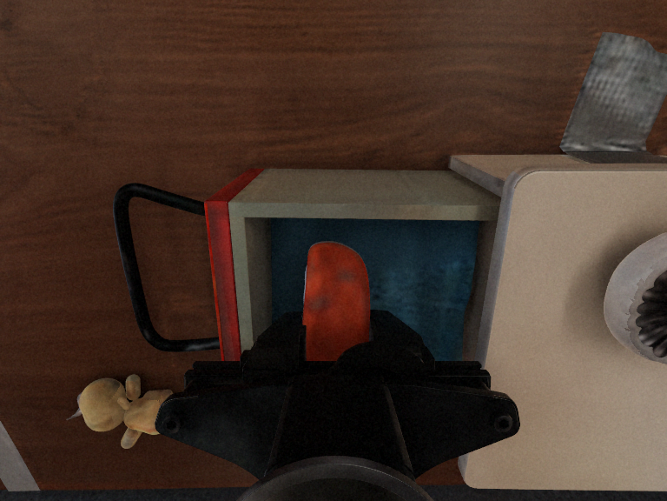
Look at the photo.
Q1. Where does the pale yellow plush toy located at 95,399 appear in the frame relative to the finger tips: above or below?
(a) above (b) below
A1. b

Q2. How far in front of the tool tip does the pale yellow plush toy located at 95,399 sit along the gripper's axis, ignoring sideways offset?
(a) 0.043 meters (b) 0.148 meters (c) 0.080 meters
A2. c

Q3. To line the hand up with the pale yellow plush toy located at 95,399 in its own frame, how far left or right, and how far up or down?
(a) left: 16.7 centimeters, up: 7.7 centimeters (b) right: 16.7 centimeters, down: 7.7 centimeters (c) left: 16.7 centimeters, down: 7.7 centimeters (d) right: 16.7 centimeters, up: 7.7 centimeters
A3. c

